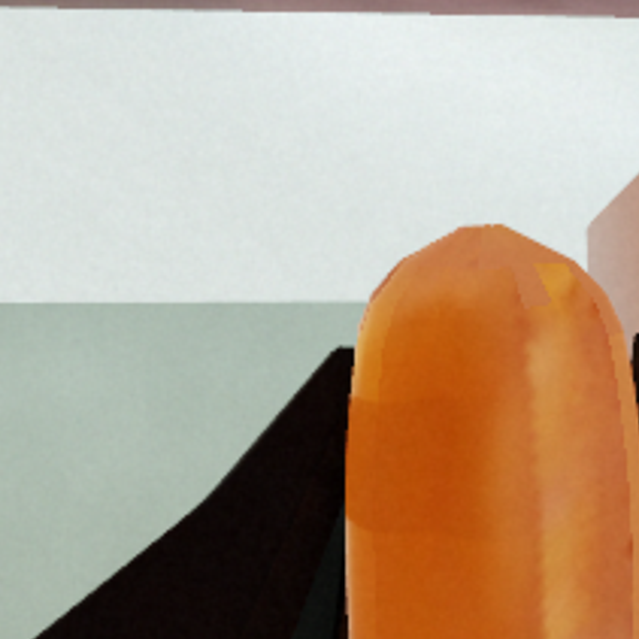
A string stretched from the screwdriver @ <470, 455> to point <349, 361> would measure 2 centimetres.
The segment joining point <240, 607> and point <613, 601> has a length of 4 centimetres.
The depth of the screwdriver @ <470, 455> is 9 centimetres.
